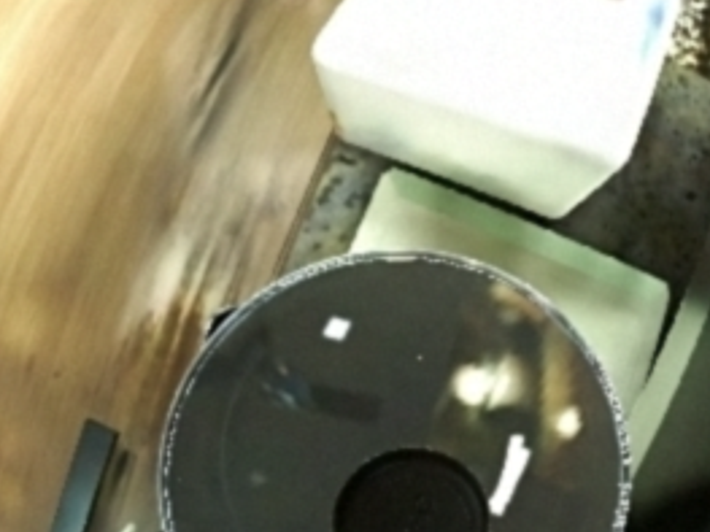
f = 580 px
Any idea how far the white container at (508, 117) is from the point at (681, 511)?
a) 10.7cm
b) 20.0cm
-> b)
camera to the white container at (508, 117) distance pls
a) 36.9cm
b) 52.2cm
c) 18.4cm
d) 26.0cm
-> d)
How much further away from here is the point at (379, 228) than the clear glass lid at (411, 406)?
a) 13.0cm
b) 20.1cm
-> a)
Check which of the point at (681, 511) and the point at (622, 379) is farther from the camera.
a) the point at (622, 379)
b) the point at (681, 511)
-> a)
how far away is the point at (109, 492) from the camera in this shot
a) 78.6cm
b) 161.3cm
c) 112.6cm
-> c)
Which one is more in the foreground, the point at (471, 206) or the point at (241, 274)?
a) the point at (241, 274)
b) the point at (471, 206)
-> b)
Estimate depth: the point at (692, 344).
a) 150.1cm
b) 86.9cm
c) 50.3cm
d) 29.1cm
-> d)
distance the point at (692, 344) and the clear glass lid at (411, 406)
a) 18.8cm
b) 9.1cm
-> a)
